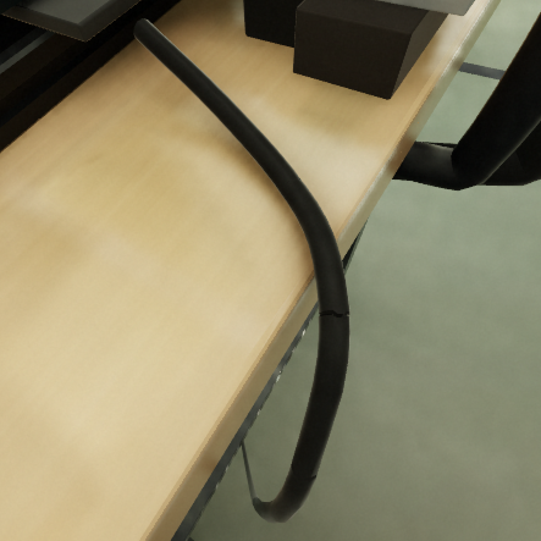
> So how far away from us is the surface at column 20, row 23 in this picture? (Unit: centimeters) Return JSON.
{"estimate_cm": 11.0}
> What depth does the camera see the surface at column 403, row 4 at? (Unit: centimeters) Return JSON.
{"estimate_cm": 10.5}
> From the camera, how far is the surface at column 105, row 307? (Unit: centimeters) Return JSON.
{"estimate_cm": 8.2}
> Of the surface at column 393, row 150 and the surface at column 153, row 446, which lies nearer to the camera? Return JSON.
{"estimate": "surface at column 153, row 446"}
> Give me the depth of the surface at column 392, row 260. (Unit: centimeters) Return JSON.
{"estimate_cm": 95.5}
